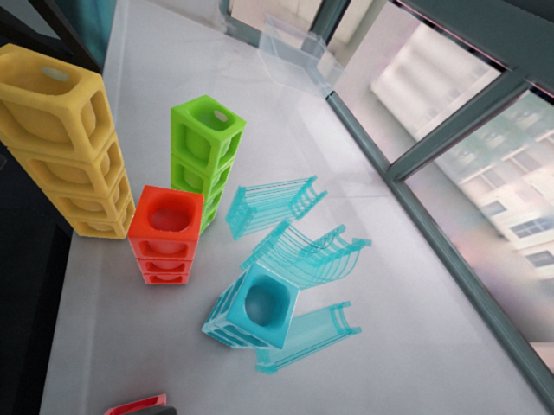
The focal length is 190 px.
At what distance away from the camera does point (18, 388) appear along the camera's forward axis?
39.1 cm

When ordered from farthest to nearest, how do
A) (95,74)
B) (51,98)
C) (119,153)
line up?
(119,153)
(95,74)
(51,98)

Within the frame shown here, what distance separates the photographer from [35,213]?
1.812 ft

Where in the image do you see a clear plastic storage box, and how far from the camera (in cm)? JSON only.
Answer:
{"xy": [284, 44], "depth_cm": 61.2}

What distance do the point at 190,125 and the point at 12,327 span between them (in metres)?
0.688

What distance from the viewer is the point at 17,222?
52.6cm

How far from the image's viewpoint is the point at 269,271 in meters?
0.150

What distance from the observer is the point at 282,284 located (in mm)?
149

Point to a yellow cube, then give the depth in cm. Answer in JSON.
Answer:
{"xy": [41, 85], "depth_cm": 11.9}

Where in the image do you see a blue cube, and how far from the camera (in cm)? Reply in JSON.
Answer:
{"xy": [243, 310], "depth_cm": 12.9}

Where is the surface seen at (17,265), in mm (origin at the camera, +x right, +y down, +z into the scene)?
(-658, 148, 482)

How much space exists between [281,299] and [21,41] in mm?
261

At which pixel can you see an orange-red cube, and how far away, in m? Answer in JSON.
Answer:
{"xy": [157, 242], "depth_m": 0.144}

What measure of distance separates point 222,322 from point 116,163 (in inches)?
6.95

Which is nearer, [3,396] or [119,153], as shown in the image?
[119,153]

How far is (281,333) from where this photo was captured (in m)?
0.130

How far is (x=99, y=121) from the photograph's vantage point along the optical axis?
148mm

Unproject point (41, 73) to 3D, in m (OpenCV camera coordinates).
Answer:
(-0.148, -0.084, 0.119)

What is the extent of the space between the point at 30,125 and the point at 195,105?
9.7cm

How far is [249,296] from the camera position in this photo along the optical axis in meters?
0.154

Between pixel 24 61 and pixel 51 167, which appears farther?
pixel 51 167

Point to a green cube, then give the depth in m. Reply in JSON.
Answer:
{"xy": [210, 126], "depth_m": 0.167}
